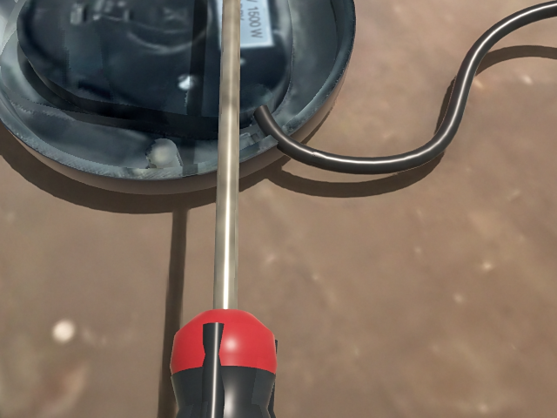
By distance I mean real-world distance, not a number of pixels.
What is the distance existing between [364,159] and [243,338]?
11.7 centimetres

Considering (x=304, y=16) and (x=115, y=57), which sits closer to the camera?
(x=115, y=57)

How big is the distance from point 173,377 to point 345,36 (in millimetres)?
167

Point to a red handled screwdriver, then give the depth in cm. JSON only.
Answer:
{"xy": [222, 375], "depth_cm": 10.3}

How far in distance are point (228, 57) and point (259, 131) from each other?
2.98 inches

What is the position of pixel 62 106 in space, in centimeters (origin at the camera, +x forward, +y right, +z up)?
(22.9, -8.6, 4.1)

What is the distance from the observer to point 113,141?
22.2 centimetres

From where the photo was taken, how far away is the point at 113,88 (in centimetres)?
22.1

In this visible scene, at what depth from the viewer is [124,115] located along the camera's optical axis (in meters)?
0.224

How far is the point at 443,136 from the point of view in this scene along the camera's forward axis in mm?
215

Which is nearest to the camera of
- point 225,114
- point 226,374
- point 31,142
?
point 226,374

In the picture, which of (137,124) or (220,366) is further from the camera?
(137,124)

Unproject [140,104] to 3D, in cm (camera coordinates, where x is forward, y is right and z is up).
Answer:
(21.7, -5.2, 3.9)

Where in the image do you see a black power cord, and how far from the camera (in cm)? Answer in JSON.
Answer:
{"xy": [352, 162], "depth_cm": 20.8}

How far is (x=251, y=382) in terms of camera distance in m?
0.105

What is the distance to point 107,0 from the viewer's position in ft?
0.790

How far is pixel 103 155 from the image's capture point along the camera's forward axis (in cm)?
22.0

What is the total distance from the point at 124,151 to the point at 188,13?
0.064m

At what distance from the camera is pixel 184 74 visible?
0.223 meters
